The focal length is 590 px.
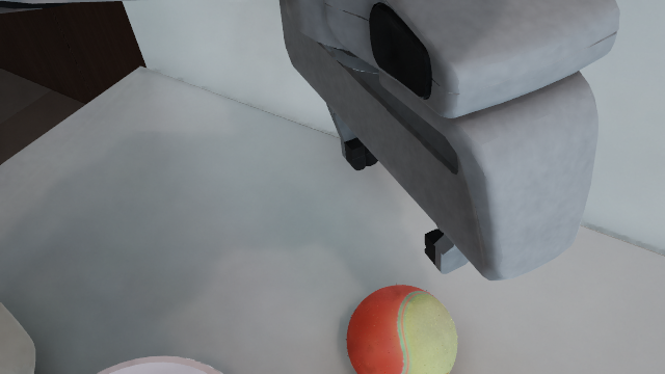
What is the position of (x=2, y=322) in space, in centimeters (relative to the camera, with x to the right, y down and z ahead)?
(-19.3, 7.9, 34.6)

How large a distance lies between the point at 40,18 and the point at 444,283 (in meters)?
1.715

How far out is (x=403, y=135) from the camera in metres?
0.241

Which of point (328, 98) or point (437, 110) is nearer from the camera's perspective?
point (437, 110)

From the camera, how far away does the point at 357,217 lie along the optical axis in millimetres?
470

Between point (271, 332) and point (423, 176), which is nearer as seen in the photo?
point (423, 176)

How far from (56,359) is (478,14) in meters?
0.368

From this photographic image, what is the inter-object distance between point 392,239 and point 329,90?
180 mm

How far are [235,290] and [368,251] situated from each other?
10.2 cm

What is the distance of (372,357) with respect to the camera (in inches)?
12.86

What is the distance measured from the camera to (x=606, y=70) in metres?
0.362

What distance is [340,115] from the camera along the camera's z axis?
30.3 cm

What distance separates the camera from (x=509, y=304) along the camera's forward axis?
40.1 centimetres

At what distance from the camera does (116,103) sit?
61.2 cm

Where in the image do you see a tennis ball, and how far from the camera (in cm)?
(410, 343), 32.1 cm

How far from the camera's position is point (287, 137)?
548 millimetres

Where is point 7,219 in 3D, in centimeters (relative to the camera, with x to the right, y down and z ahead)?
(-27.7, 2.8, 50.5)

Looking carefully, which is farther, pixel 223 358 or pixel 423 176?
pixel 223 358
